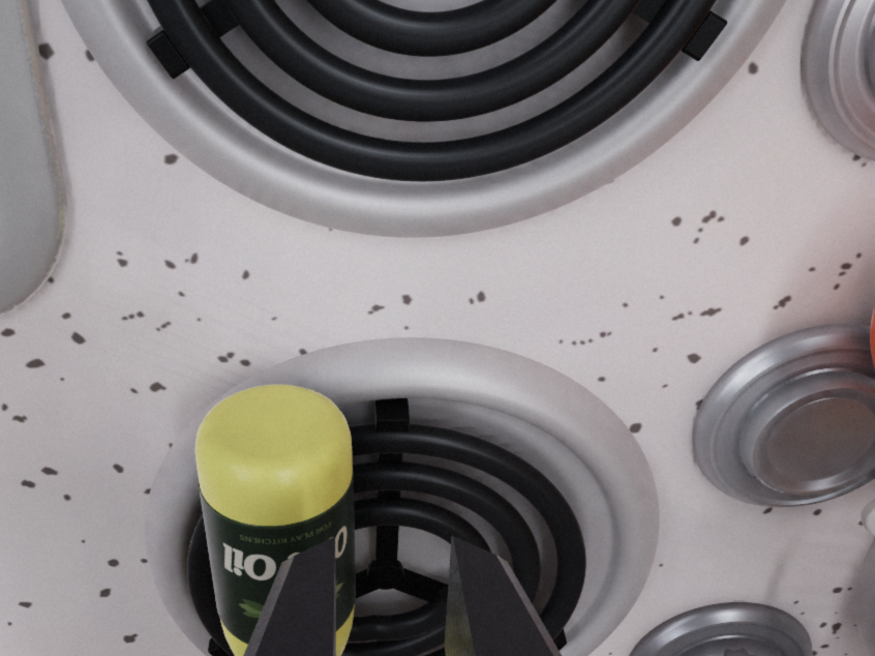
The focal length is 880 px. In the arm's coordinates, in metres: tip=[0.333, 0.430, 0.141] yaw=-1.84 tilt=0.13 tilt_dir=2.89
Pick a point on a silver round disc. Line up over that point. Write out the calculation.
Silver round disc: at (764, 421)
Going straight down, the gripper lands at: (380, 395)
Offset right in the image ≈ 0.090 m
Offset up in the image ≈ -0.008 m
Image right, in the arm's axes = (cos(yaw), sin(yaw)) = (cos(-1.84), sin(-1.84)) = (-0.266, -0.964)
Image up, in the arm's axes = (-sin(yaw), cos(yaw)) = (0.964, -0.266)
Move = offset right * image right + offset up * image up = 0.090 * (-0.266, -0.964) + (-0.008) * (0.964, -0.266) = (-0.032, -0.085) m
Goal = tip + move = (0.333, 0.430) + (-0.032, -0.085) = (0.301, 0.345) m
Distance to move = sqrt((-0.032)^2 + (-0.085)^2) = 0.091 m
Lined up before moving (within 0.02 m)? 0.091 >= 0.02, so no
